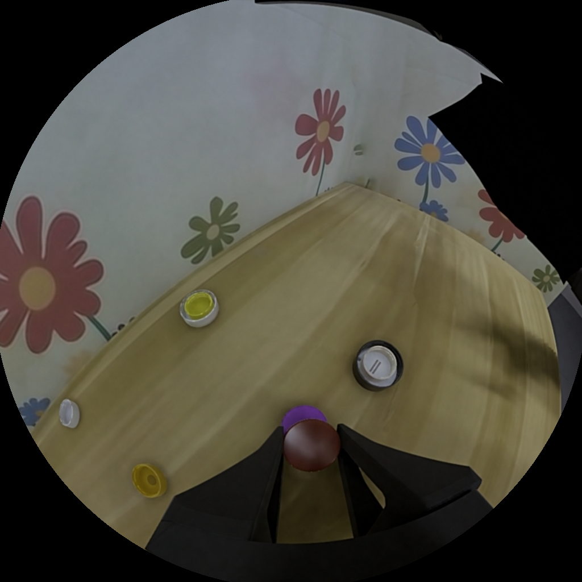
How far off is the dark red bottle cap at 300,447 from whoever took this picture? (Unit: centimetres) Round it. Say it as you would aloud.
eight centimetres
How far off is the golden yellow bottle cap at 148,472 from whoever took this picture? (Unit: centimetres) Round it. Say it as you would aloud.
nine centimetres
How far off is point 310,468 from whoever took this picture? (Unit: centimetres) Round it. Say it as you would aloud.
seven centimetres
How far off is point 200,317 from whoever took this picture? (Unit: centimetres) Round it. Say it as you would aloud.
eighteen centimetres
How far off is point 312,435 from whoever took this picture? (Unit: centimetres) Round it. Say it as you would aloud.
eight centimetres
